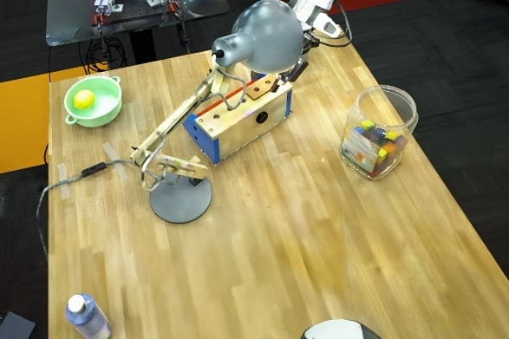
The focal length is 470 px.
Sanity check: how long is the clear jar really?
8.4 in.
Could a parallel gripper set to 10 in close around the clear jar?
Yes.
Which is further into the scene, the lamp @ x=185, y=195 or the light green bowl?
The light green bowl.
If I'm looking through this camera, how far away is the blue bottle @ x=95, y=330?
33.4 in.
